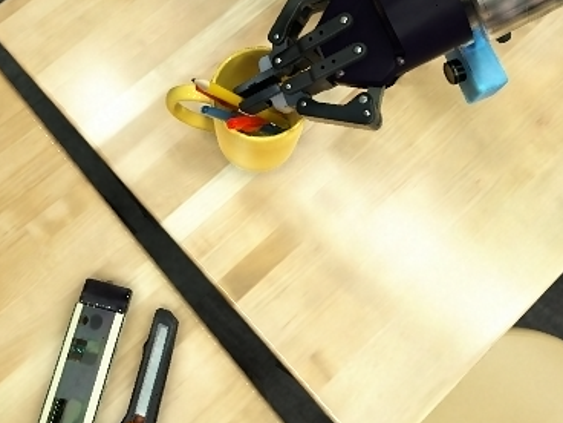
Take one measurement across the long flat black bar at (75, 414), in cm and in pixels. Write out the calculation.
True span ~ 4.7 cm
Endpoints: (43, 405), (96, 421)
Apparent span = sqrt((96 - 43)**2 + (421 - 405)**2) = 55 px
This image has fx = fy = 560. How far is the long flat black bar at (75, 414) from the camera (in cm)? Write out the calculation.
Depth = focal length * true span / apparent span = 560 * 4.7 / 55 = 47.9 cm
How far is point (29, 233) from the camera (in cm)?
54.0
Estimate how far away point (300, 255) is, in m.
0.528
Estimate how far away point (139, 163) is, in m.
0.559
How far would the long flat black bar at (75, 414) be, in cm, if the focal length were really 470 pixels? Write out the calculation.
Depth = focal length * true span / apparent span = 470 * 4.7 / 55 = 40.2 cm
